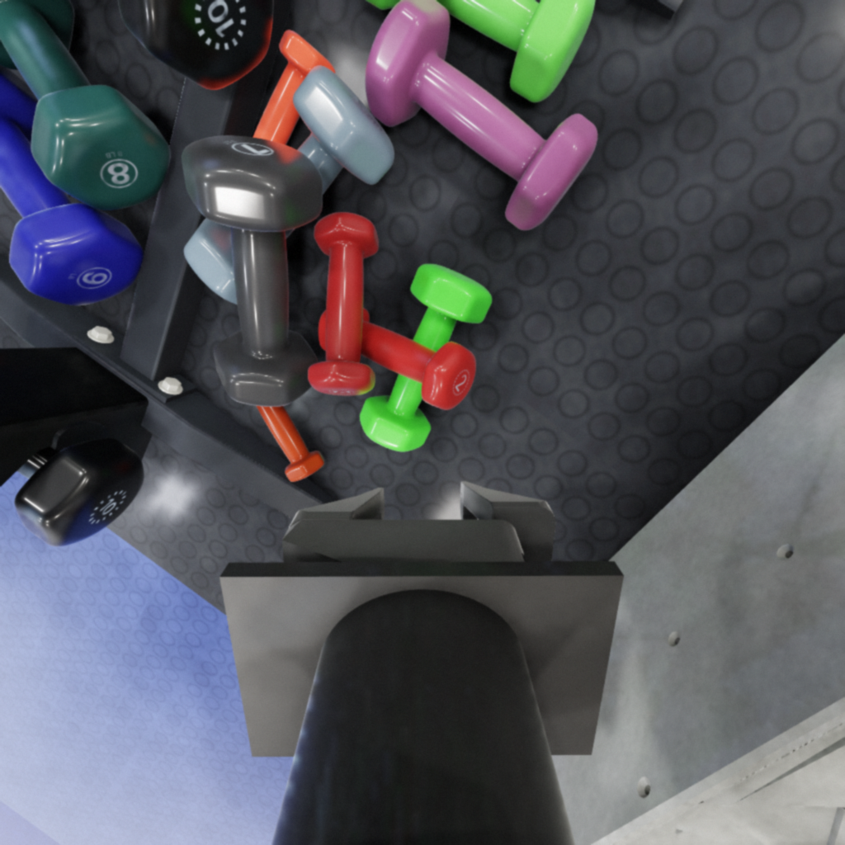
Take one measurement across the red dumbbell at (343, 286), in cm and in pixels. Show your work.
Actual size ~ 14.3 cm
Endpoints: (341, 395), (345, 212)
Size in pixels = sqrt((345 - 341)**2 + (395 - 212)**2) = 183 px
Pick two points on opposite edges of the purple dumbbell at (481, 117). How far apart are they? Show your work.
Actual size ~ 15.6 cm
Endpoints: (376, 36), (570, 186)
Size in pixels = sqrt((570 - 376)**2 + (186 - 36)**2) = 245 px
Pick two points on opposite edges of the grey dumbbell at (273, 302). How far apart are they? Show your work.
Actual size ~ 19.5 cm
Endpoints: (246, 136), (290, 402)
Size in pixels = sqrt((290 - 246)**2 + (402 - 136)**2) = 270 px
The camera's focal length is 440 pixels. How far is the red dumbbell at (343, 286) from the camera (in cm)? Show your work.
Depth = focal length * actual size / size in pixels = 440 * 14.3 / 183 = 34.4 cm
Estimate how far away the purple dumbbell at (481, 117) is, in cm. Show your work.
Depth = focal length * actual size / size in pixels = 440 * 15.6 / 245 = 28.0 cm
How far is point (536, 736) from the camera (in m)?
0.089
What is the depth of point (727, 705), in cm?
21.1
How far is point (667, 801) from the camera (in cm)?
21.0
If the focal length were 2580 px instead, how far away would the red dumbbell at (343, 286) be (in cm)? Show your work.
Depth = focal length * actual size / size in pixels = 2580 * 14.3 / 183 = 201.6 cm
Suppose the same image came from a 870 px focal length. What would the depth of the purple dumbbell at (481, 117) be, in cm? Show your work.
Depth = focal length * actual size / size in pixels = 870 * 15.6 / 245 = 55.4 cm
